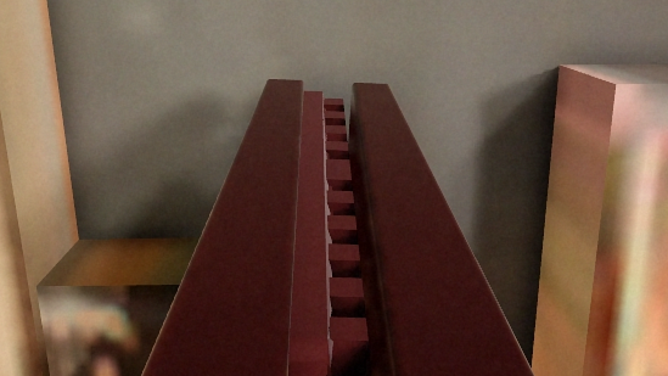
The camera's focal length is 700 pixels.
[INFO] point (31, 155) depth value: 8.4 centimeters
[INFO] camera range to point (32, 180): 8.4 centimeters
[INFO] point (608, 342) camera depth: 8.6 centimeters
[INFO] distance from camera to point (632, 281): 8.4 centimeters
